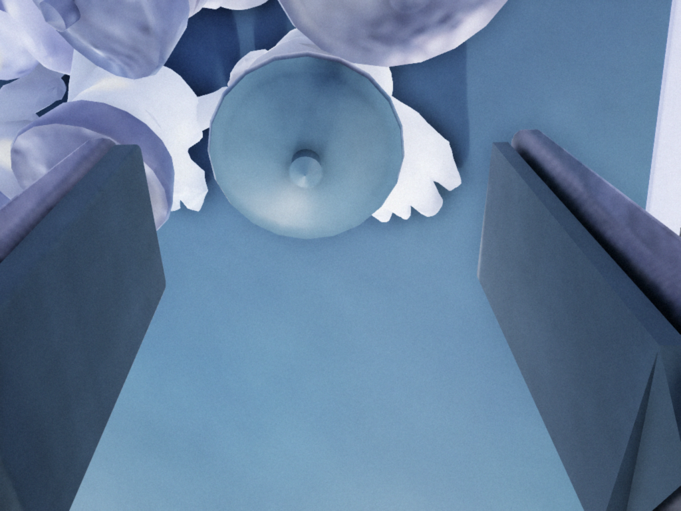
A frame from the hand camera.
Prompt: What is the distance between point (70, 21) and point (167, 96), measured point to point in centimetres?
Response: 3.1

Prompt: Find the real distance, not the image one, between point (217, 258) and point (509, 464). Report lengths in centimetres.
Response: 9.6

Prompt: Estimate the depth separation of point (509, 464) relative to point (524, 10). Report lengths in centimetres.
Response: 5.3

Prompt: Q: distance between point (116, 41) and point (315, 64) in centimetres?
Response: 3.2

